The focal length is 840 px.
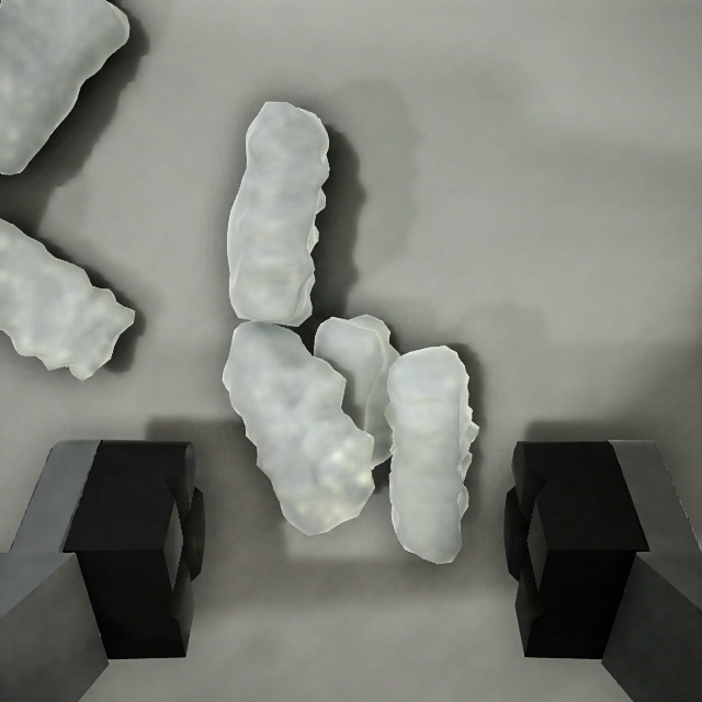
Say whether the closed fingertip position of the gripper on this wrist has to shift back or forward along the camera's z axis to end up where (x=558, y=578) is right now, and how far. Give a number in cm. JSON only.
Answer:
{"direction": "back", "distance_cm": 1.8}

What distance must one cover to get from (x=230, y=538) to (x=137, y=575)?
0.04m

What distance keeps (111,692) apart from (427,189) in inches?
3.46

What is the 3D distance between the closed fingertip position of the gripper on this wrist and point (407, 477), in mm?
8

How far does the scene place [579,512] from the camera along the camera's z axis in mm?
82

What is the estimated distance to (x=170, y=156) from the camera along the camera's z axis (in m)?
0.10

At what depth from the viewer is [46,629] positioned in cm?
7.8

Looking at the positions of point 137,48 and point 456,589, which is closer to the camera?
point 137,48

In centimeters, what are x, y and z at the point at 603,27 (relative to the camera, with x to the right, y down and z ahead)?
(2.9, -3.7, 9.5)

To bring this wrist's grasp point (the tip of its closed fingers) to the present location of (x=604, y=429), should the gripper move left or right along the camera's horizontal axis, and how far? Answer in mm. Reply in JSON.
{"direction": "right", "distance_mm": 33}

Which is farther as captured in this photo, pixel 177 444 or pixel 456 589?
pixel 456 589

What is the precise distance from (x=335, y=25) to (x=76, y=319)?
0.04 metres

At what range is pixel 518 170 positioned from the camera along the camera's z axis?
0.331 feet

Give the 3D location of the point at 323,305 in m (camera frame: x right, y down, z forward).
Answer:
(-0.004, -0.006, 0.107)

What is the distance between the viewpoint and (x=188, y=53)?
3.81 inches

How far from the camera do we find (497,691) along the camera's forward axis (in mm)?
126

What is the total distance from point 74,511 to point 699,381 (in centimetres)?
7.8

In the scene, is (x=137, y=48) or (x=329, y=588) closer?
(x=137, y=48)

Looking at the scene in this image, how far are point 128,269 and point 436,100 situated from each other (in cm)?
4.3

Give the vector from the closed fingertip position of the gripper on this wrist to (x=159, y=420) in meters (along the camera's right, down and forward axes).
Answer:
(-0.026, -0.005, 0.013)

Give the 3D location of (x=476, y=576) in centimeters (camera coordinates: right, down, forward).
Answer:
(1.8, 3.2, 12.0)

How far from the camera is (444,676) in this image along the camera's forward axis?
12.6 cm

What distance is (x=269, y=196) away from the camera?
0.09 meters

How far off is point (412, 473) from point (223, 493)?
3.3cm

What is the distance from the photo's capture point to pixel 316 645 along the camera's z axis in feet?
0.41
